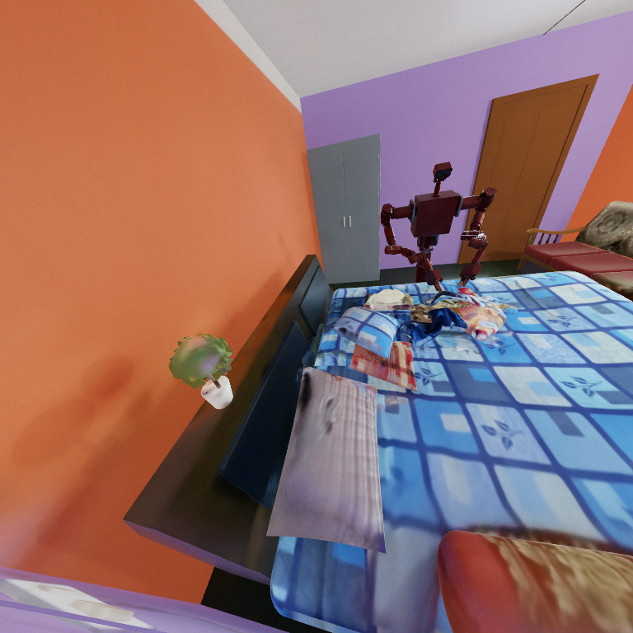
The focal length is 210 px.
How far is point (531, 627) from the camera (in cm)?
40.1
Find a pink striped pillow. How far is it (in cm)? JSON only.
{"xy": [318, 503], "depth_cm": 62.4}
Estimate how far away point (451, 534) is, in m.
0.553
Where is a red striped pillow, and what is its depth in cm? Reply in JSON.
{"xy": [399, 370], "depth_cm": 103.4}
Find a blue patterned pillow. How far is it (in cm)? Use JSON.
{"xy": [373, 330], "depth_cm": 114.1}
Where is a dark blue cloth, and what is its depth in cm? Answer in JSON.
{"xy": [418, 331], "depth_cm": 128.6}
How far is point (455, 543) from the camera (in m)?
0.525
